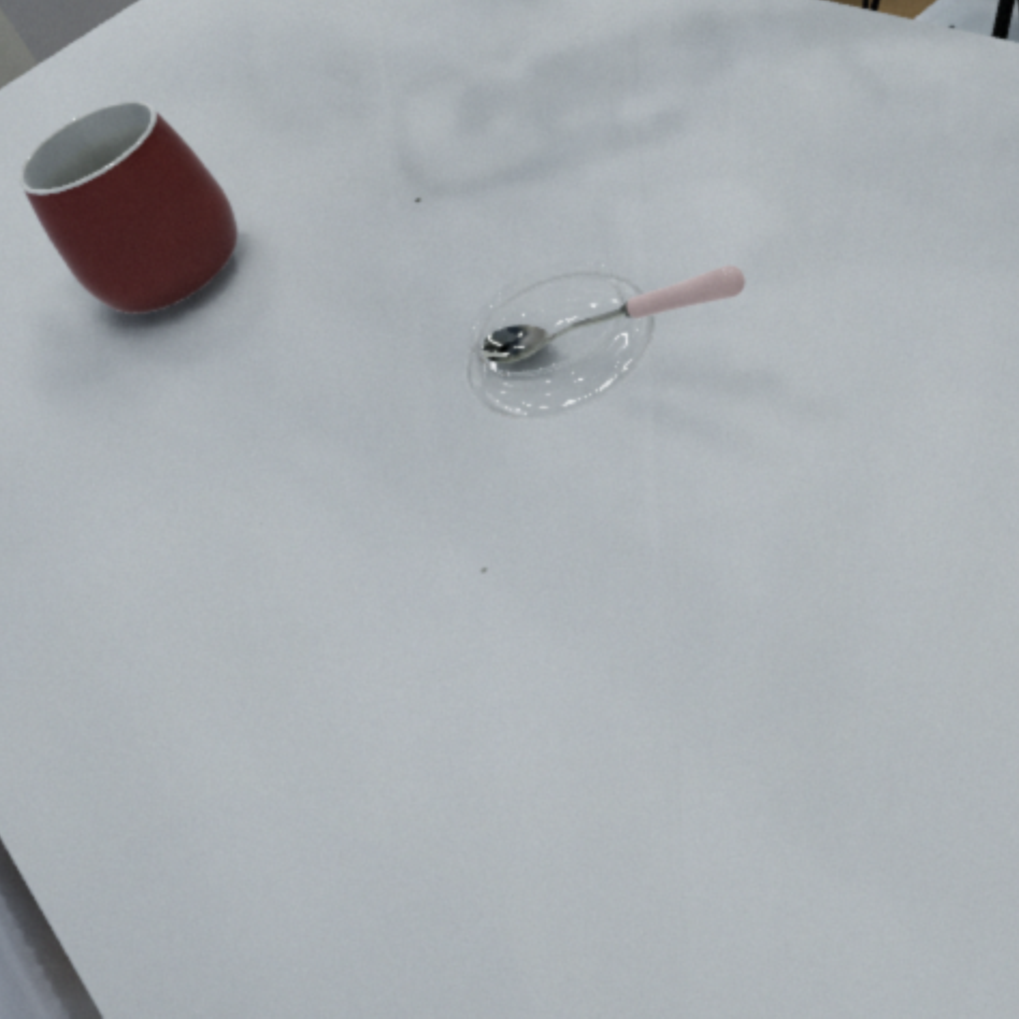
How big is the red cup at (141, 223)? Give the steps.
Actual size ≈ 11.9 cm
Edges: (73, 120), (190, 296)
Size in pixels = √((190 − 73)² + (296 − 120)²) = 211 px
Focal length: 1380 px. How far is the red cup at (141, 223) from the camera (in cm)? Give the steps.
Depth = focal length × actual size ÷ size in pixels = 1380 × 11.9 ÷ 211 = 77.8 cm
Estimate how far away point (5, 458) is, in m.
0.718
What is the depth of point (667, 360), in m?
0.610
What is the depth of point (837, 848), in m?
0.423
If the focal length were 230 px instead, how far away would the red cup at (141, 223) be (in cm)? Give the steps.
Depth = focal length × actual size ÷ size in pixels = 230 × 11.9 ÷ 211 = 13.0 cm
